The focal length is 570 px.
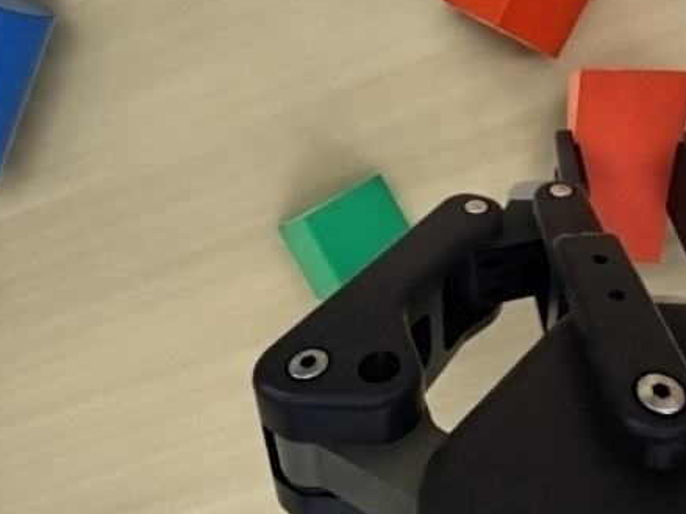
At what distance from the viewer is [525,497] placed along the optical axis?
69 millimetres

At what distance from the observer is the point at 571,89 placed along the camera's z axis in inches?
5.76

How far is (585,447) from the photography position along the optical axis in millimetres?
72

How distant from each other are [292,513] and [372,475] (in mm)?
23

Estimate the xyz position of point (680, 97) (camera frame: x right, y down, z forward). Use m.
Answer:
(0.085, -0.039, 0.123)

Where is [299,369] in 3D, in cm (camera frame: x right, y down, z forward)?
(-0.4, 1.4, 8.8)

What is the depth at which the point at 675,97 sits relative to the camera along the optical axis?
12.3cm

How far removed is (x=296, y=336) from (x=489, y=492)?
0.037 metres

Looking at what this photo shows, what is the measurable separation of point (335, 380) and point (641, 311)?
0.044 m

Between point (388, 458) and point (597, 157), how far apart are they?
0.321 feet

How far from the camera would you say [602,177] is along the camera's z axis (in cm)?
14.4

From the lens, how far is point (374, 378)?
0.297ft

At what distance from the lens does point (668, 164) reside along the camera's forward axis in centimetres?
13.6

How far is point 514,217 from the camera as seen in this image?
0.120 m

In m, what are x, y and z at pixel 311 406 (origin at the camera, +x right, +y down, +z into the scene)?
(-0.002, 0.018, 0.085)

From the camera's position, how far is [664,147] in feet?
0.437
